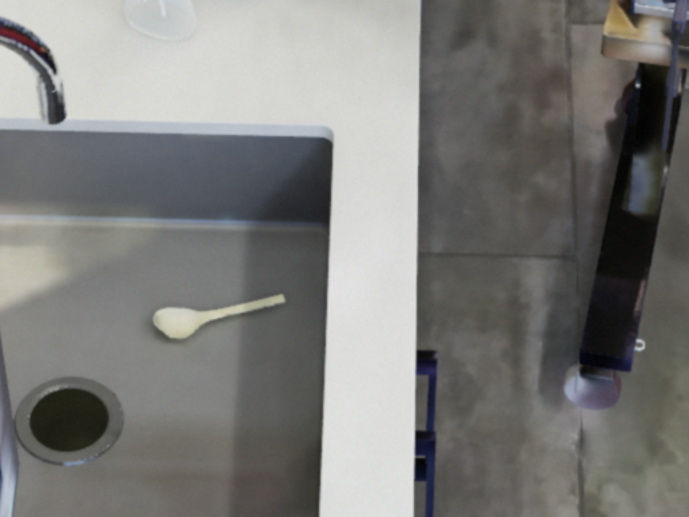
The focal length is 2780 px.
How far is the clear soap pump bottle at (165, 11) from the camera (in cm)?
310.2
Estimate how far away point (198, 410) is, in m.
2.89
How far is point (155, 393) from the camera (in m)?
2.90
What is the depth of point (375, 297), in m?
2.77
